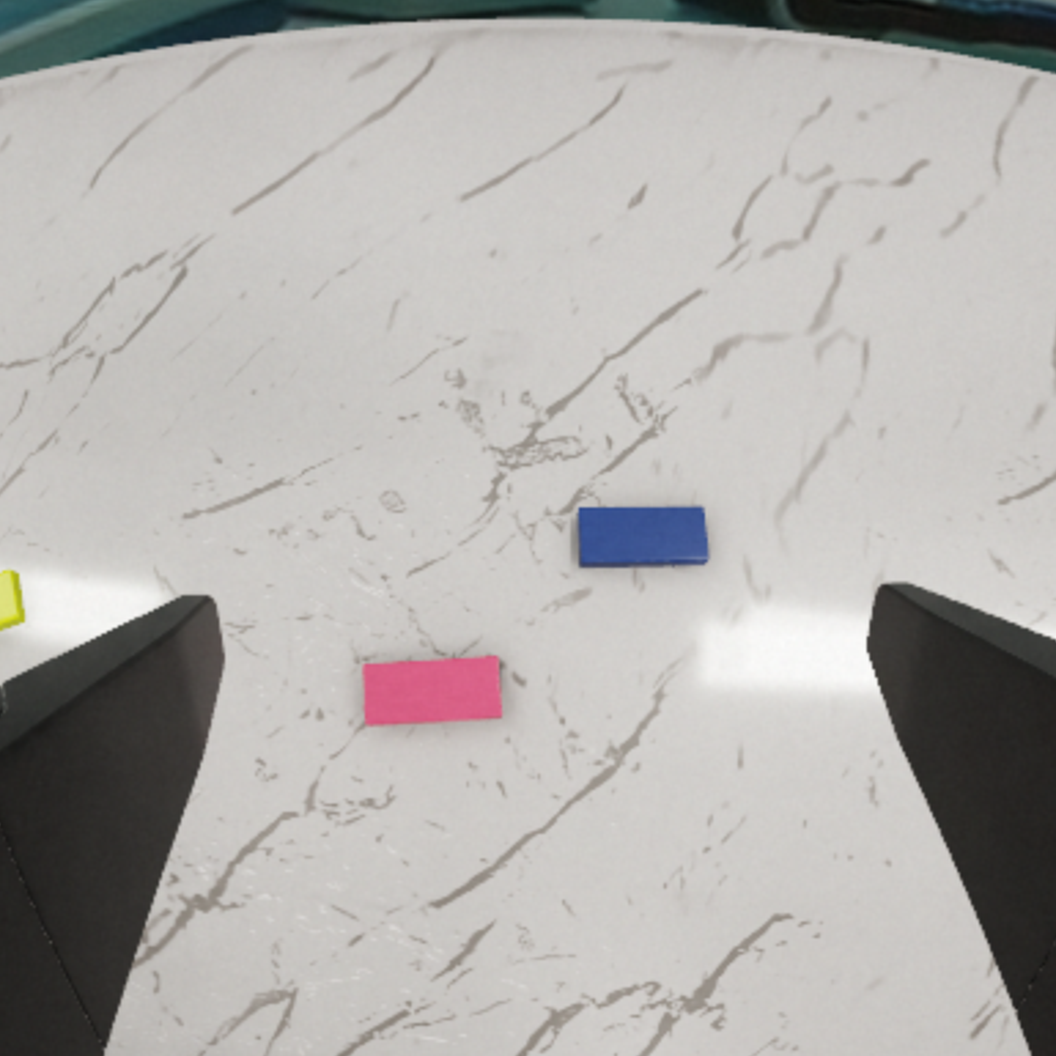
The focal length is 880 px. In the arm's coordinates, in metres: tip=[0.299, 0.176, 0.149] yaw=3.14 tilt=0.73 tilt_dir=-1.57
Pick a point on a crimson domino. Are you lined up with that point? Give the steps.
Crimson domino: at (415, 684)
Where the gripper would land if lowered vertically: (518, 747)
Offset right in the image: about -0.032 m
Offset up in the image: about 0.020 m
Image right, in the arm's axes = (cos(yaw), sin(yaw)) = (cos(3.14), sin(3.14)) = (-1.000, 0.002)
Image up, in the arm's axes = (-sin(yaw), cos(yaw)) = (-0.002, -1.000)
Move = offset right * image right + offset up * image up = -0.032 * (-1.000, 0.002) + 0.020 * (-0.002, -1.000) = (0.032, -0.020) m
Target = tip + move = (0.299, 0.176) + (0.032, -0.020) = (0.331, 0.156) m
Length of the move = sqrt(0.032^2 + (-0.020)^2) = 0.038 m
Lined up (within 0.02 m)? 0.038 >= 0.02, so no
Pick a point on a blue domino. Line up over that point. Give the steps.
Blue domino: at (632, 533)
Where the gripper would land if lowered vertically: (518, 747)
Offset right in the image: about 0.040 m
Offset up in the image: about 0.069 m
Image right, in the arm's axes = (cos(yaw), sin(yaw)) = (cos(3.14), sin(3.14)) = (-1.000, 0.002)
Image up, in the arm's axes = (-sin(yaw), cos(yaw)) = (-0.002, -1.000)
Move = offset right * image right + offset up * image up = 0.040 * (-1.000, 0.002) + 0.069 * (-0.002, -1.000) = (-0.040, -0.069) m
Target = tip + move = (0.299, 0.176) + (-0.040, -0.069) = (0.259, 0.107) m
Length of the move = sqrt((-0.040)^2 + (-0.069)^2) = 0.080 m
Lined up before moving (within 0.02 m)? 0.080 >= 0.02, so no
